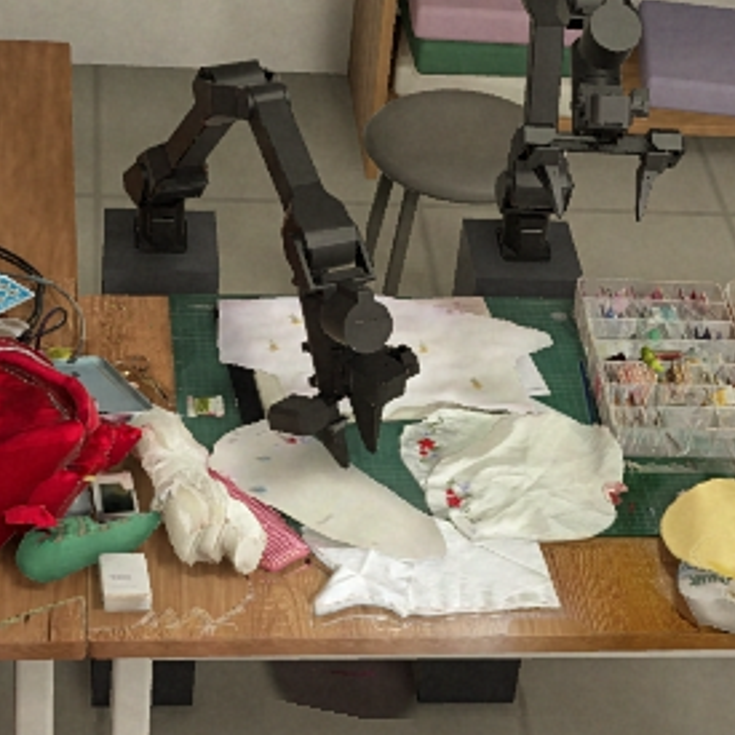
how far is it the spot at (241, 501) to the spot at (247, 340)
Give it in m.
0.30 metres.

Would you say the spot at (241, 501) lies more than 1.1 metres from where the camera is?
Yes.

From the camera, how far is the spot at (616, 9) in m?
2.60 metres.

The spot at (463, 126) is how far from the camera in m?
3.85 metres.

